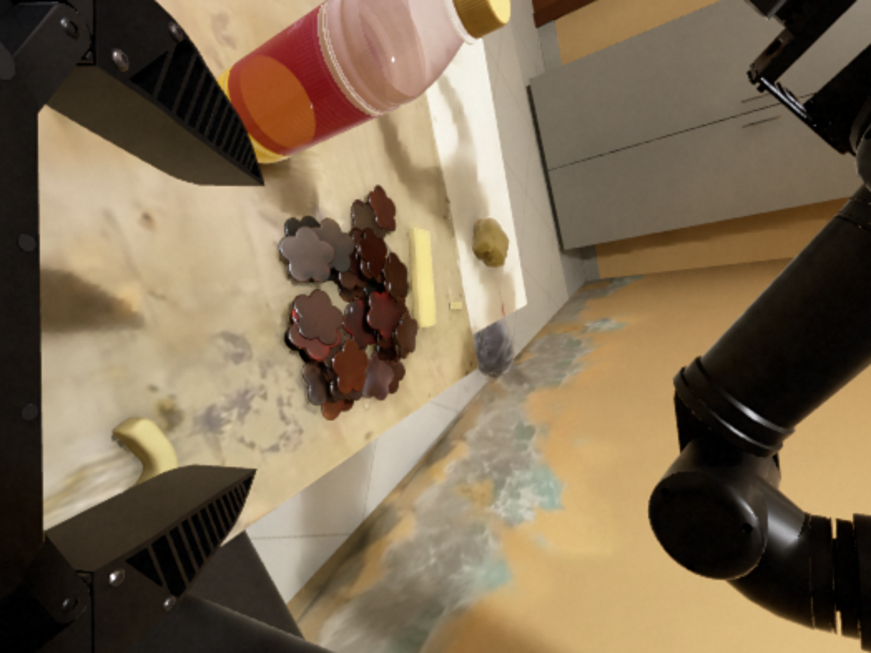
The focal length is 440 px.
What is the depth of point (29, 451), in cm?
6.4
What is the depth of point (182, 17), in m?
0.254
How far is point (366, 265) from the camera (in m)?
0.351
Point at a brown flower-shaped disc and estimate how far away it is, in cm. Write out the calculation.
Pixel: (351, 378)
Opposite edges: (344, 342), (358, 391)
Span in pixels = sqrt((358 - 344)**2 + (391 - 342)**2) = 51 px
True span ~ 4.0 cm
Distance = focal length * true span / span in pixels = 440 * 4.0 / 51 = 34.5 cm
